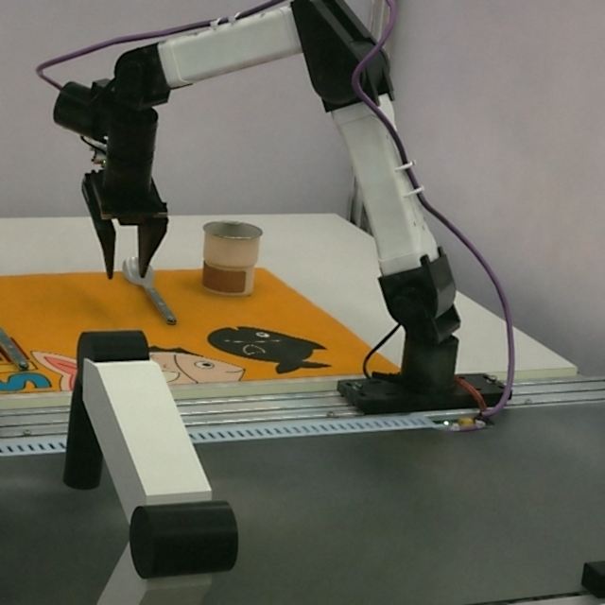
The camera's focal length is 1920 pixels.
Measured from the camera, the spoon at 165,312 is 237 cm away.
Relative to the camera, the fork at 17,359 sits at a depth of 215 cm.
Seen from the camera, the point at 151,579 lies at a depth of 121 cm.
The distance from the fork at 17,359 to the spoon at 165,312 is 27 cm.
